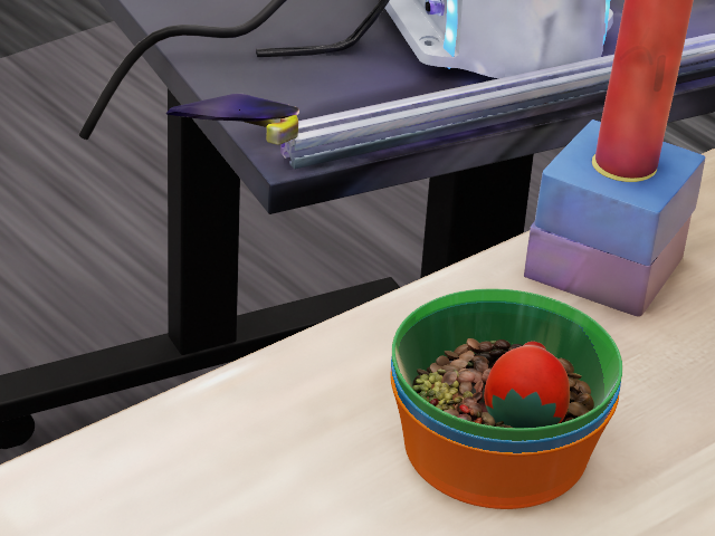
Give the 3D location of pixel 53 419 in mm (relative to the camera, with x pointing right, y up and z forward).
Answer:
(-402, -200, 2552)

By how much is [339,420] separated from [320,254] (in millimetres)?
1837

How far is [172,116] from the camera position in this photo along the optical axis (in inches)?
92.75

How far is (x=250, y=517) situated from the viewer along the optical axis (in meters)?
0.988

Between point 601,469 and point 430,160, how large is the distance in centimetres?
50.7

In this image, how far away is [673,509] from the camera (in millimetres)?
1010

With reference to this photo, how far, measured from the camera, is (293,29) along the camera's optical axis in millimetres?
1633

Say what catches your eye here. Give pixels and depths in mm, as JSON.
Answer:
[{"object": "blue bowl", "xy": [437, 426], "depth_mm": 968}, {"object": "blue block", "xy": [675, 190], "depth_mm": 1124}, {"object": "green bowl", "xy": [560, 337], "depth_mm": 1047}, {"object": "red toy", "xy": [537, 393], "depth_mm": 986}, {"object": "red cylinder block", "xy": [641, 109], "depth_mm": 1102}, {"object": "orange bowl", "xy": [472, 486], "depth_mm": 987}]

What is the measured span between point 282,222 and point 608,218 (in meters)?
1.846

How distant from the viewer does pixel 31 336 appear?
2692 mm

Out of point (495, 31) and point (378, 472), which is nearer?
point (378, 472)

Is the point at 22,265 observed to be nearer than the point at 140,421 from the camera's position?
No

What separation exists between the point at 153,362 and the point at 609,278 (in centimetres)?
144.5

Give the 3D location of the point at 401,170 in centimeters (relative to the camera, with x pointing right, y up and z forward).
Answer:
(3.4, 7.5, 148.9)

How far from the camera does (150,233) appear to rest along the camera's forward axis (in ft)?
9.539

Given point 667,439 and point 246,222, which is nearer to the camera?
point 667,439

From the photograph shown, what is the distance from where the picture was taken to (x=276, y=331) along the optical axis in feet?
8.500

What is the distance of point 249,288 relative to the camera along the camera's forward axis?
2.809 m
